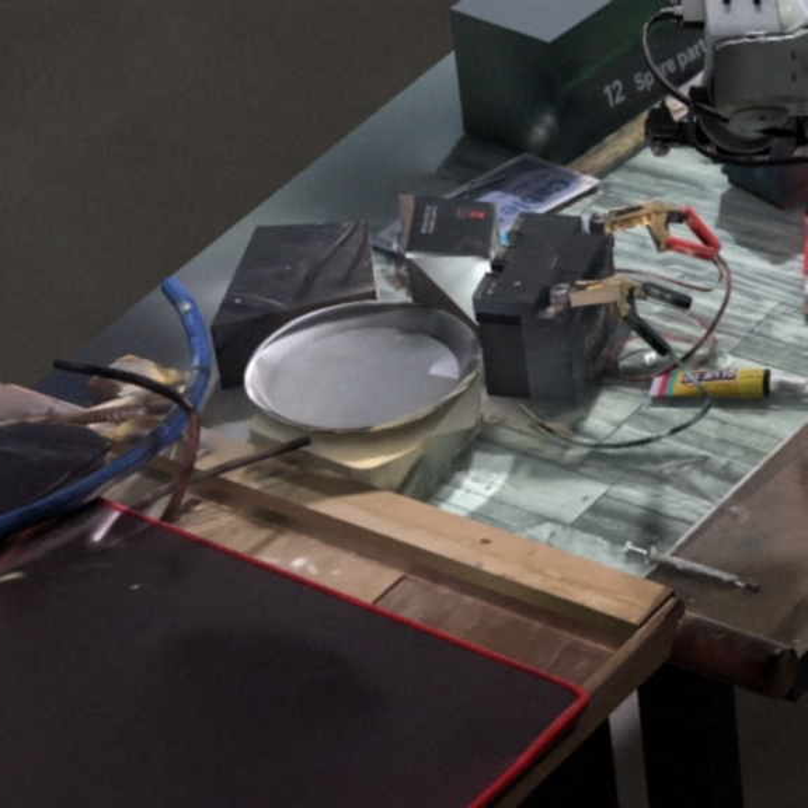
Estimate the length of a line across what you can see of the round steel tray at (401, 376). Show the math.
True span: about 16.4 cm
Edges: (244, 385), (479, 352)
Apparent span = sqrt((479 - 244)^2 + (385 - 352)^2) = 237 px
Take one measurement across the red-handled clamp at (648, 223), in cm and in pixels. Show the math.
True span: about 8.0 cm
Edges: (607, 214), (717, 240)
Apparent span = sqrt((717 - 607)^2 + (240 - 214)^2) = 113 px
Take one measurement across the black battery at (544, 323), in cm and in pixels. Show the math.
True span: about 13.9 cm
Edges: (543, 401), (546, 213)
Apparent span = sqrt((546 - 543)^2 + (401 - 213)^2) = 188 px
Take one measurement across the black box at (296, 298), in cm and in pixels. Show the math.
True span: about 11.4 cm
Edges: (217, 311), (377, 285)
Apparent span = sqrt((377 - 217)^2 + (311 - 285)^2) = 162 px
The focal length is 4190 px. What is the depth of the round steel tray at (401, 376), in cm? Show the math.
Distance = focal length * true span / apparent span = 4190 * 16.4 / 237 = 289.9 cm
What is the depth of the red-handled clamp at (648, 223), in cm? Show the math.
Distance = focal length * true span / apparent span = 4190 * 8.0 / 113 = 296.6 cm
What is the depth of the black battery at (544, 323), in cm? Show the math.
Distance = focal length * true span / apparent span = 4190 * 13.9 / 188 = 309.8 cm
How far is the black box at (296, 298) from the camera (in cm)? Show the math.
Distance = focal length * true span / apparent span = 4190 * 11.4 / 162 = 294.9 cm
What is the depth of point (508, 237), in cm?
295.5
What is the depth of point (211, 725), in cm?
260.0
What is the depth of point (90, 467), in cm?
284.4
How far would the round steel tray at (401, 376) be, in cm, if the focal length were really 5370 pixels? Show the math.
Distance = focal length * true span / apparent span = 5370 * 16.4 / 237 = 371.6 cm
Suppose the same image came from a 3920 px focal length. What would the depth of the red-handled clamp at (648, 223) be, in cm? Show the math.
Distance = focal length * true span / apparent span = 3920 * 8.0 / 113 = 277.5 cm
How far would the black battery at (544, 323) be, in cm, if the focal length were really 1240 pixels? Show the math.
Distance = focal length * true span / apparent span = 1240 * 13.9 / 188 = 91.7 cm
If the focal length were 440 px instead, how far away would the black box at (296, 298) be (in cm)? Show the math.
Distance = focal length * true span / apparent span = 440 * 11.4 / 162 = 31.0 cm
